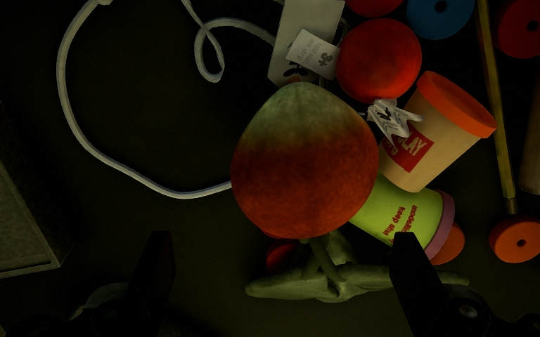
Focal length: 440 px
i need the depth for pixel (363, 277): 9.7 inches
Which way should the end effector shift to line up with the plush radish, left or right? right
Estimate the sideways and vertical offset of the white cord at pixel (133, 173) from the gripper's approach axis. left 3.6 inches, then down 1.0 inches
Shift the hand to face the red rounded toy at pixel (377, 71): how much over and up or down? right 1.8 inches, then up 2.0 inches
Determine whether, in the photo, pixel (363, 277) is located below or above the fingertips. below
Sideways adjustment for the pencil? right 5.7 inches
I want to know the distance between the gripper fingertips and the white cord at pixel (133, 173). 5.4 inches
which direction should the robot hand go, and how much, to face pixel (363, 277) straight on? right 1.9 inches, then down 2.4 inches
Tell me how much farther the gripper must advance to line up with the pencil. 3.7 inches
